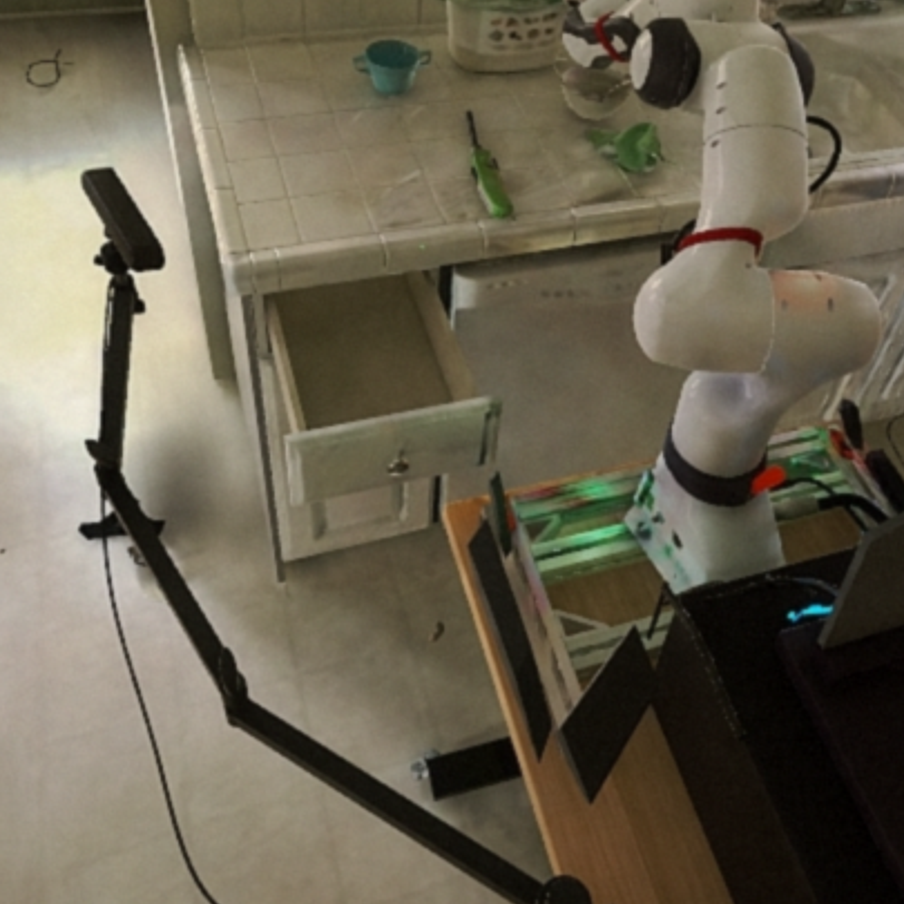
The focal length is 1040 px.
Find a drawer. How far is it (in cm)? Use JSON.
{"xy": [389, 367], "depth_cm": 165.3}
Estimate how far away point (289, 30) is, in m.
1.948
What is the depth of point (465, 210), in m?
1.669
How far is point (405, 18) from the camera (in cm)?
201.9
